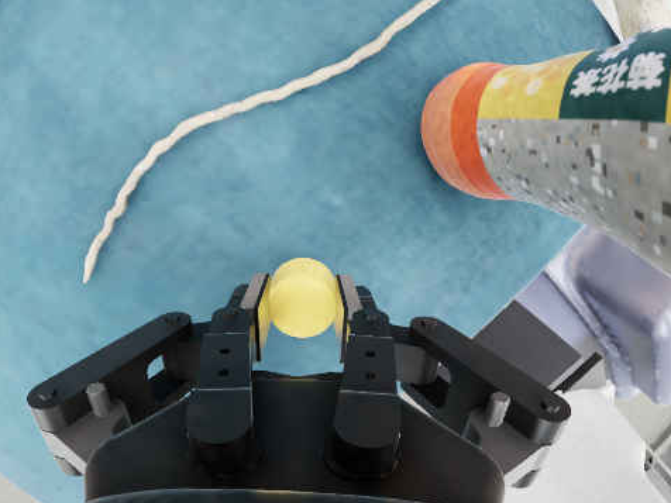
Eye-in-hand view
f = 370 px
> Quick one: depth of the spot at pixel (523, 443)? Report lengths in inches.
2.8 inches
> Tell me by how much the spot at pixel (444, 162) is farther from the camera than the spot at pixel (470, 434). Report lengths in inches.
3.3 inches
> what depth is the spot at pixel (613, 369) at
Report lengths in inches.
14.8 inches
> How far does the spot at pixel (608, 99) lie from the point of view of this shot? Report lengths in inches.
2.6 inches
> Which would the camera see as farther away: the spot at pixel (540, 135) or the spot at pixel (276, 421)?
the spot at pixel (540, 135)
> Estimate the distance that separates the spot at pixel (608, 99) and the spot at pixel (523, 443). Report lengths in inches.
3.2 inches
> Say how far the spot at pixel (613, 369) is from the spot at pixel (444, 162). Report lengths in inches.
17.2 inches
